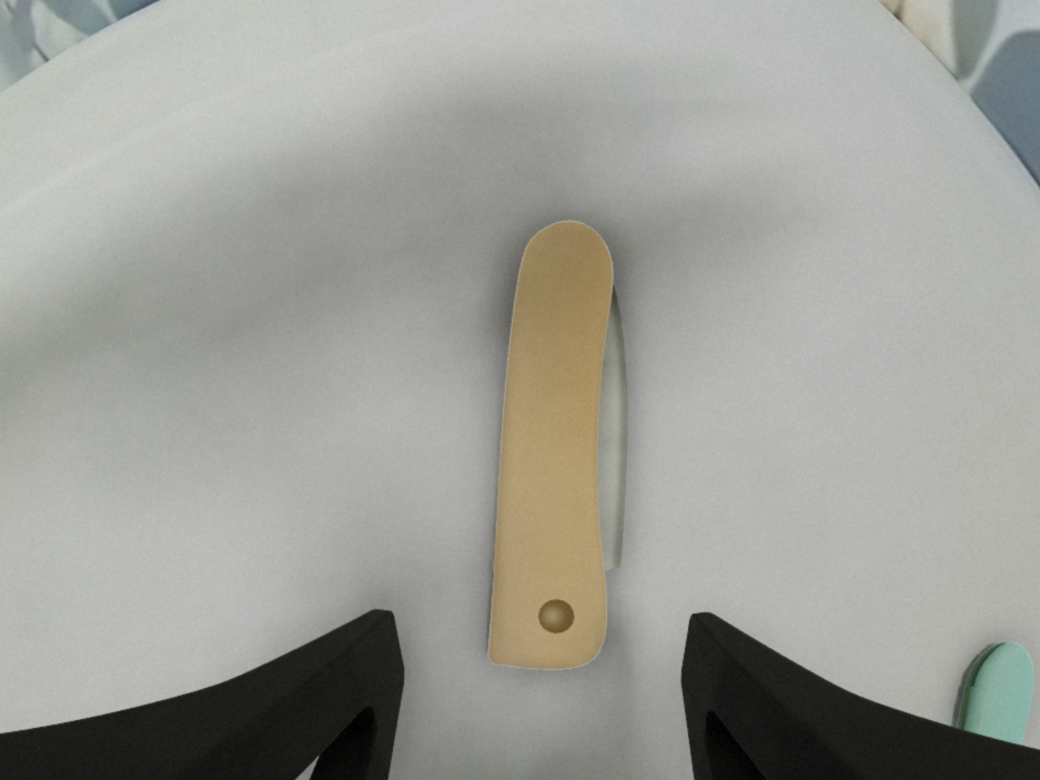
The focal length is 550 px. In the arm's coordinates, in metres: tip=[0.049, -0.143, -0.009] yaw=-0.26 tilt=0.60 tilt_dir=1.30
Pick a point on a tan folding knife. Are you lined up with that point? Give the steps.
Tan folding knife: pixel (534, 626)
Spot straight below the gripper: (544, 631)
Offset right in the picture ≈ -0.002 m
Offset up in the picture ≈ 0.001 m
Picture right, in the arm's axes = (cos(yaw), sin(yaw)) = (cos(-0.26), sin(-0.26)) = (0.966, -0.257)
Picture up, in the arm's axes = (-sin(yaw), cos(yaw)) = (0.257, 0.966)
Move = offset right × picture right + offset up × picture up = -0.002 × (0.966, -0.257) + 0.001 × (0.257, 0.966) = (-0.002, 0.001) m
New position = tip + move = (0.049, -0.143) + (-0.002, 0.001) = (0.047, -0.142) m
Length of the move = √((-0.002)² + 0.001²) = 0.002 m
Lined up (within 0.02 m)? 0.002 < 0.02, so yes
